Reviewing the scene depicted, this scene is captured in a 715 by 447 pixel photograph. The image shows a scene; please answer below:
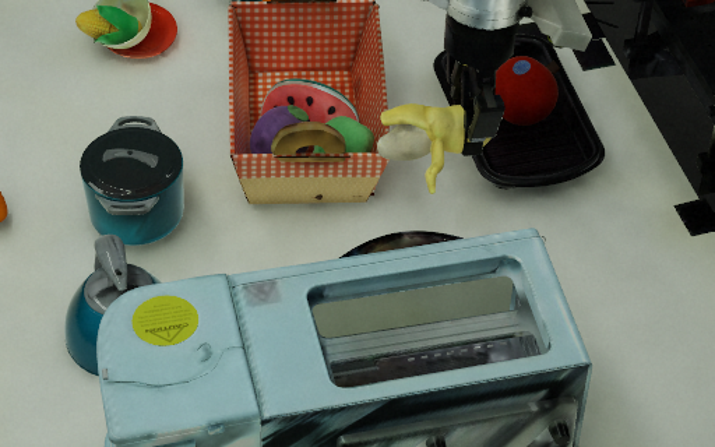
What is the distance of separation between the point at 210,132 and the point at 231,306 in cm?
49.2

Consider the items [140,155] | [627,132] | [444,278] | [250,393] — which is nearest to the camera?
[250,393]

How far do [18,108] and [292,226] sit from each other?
1.251 feet

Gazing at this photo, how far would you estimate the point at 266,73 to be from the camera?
88.60 inches

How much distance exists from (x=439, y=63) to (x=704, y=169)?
344 millimetres

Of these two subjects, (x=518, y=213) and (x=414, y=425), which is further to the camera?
(x=518, y=213)

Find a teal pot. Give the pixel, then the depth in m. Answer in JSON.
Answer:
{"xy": [112, 215], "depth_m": 2.029}

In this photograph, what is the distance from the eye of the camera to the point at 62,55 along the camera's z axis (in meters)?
2.28

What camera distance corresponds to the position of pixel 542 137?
2197mm

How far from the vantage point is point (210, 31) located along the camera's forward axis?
2316 mm

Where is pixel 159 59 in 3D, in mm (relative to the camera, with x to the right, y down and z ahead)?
(-245, -203, 2279)

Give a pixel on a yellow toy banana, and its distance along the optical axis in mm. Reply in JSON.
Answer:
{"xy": [435, 136], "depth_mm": 1974}

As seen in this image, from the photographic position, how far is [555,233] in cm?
209.9

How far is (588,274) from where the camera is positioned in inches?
81.06

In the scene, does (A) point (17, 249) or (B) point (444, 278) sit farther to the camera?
(A) point (17, 249)

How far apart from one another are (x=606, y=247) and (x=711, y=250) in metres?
0.12

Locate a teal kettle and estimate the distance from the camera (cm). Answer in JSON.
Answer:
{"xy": [106, 247], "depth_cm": 189.6}

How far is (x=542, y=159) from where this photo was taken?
2.17 m

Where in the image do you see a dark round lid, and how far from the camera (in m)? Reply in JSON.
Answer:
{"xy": [127, 171], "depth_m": 2.025}

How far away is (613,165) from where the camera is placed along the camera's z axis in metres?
2.17

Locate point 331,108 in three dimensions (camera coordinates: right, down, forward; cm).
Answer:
(-3.0, -13.4, 214.9)
